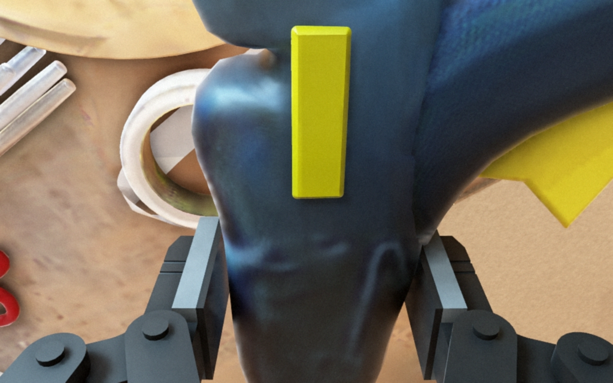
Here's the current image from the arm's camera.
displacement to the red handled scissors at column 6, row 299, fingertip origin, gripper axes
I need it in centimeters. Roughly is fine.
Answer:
left 22cm, then down 19cm, then forward 18cm
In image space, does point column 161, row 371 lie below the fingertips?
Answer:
yes
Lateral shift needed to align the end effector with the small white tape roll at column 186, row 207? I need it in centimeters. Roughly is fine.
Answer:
left 8cm
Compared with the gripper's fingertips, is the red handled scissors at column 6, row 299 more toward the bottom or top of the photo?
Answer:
bottom
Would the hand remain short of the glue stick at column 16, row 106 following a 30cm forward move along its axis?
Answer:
no
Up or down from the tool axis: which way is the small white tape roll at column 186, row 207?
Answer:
down
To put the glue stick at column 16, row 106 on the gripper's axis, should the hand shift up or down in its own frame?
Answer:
down
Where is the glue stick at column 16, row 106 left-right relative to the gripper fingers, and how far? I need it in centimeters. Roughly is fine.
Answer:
left 17cm
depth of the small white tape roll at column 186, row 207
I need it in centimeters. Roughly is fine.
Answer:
34cm
